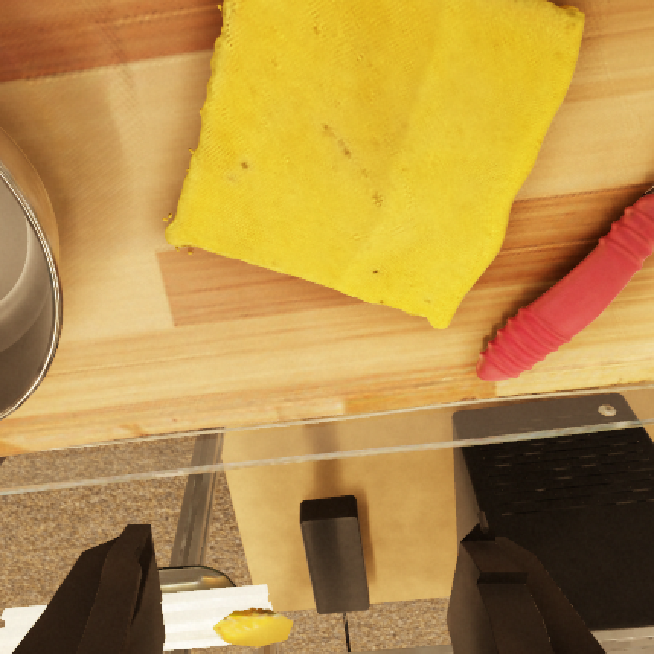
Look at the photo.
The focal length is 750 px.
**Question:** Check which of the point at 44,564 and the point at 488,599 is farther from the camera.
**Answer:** The point at 44,564.

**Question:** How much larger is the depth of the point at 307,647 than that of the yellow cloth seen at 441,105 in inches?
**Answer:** 35.1 in.

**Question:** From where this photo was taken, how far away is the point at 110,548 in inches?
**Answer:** 4.6 in.

